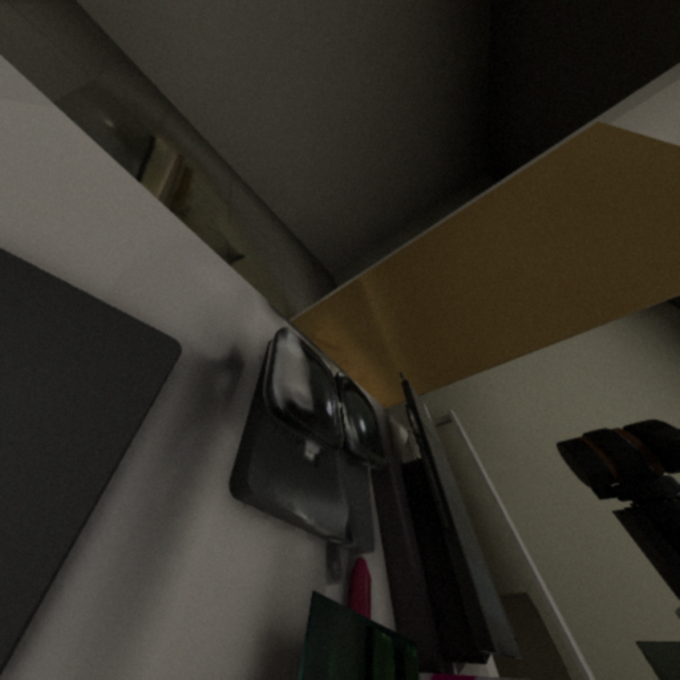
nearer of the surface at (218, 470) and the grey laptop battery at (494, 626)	The surface at (218, 470).
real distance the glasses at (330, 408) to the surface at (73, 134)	21 centimetres.
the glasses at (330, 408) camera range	15 centimetres.
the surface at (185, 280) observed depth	13 centimetres.
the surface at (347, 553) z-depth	13 centimetres.
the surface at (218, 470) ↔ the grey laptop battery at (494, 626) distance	19 centimetres.
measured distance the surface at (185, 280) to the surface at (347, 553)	20 centimetres.
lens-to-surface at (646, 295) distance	68 centimetres.
